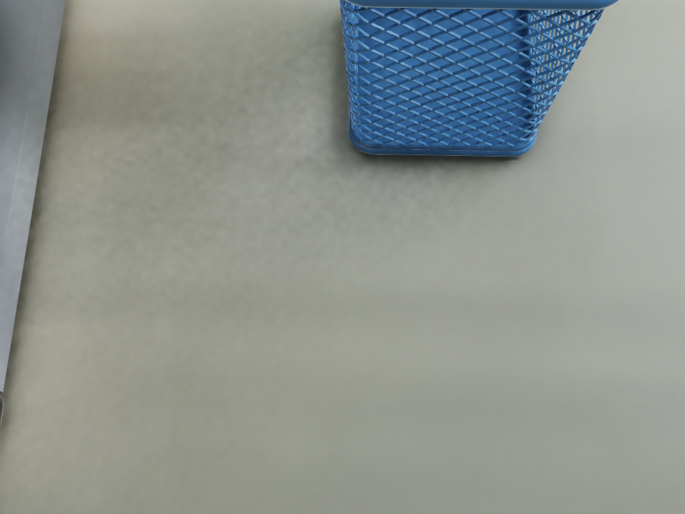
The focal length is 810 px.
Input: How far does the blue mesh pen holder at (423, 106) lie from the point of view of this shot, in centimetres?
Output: 26.1 centimetres
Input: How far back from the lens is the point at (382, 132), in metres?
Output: 0.295 metres
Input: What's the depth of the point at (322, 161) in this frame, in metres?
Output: 0.296 metres
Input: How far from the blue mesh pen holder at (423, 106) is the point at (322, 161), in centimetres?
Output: 5.0 centimetres
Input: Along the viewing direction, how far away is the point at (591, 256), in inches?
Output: 11.1 inches
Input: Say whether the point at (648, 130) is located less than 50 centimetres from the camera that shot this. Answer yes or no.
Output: yes
